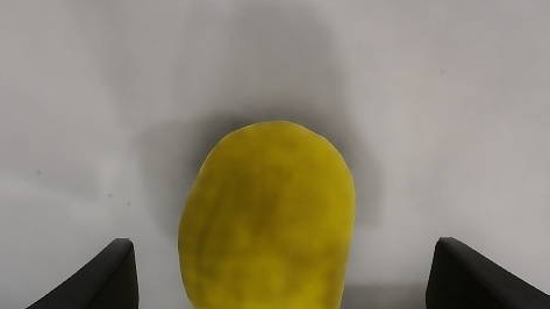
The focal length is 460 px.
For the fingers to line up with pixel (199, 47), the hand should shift 2.3 cm to the left.
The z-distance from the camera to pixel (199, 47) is 13.6 cm.
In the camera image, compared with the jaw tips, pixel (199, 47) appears higher.
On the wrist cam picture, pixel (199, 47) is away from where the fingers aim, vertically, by 5.5 cm up.
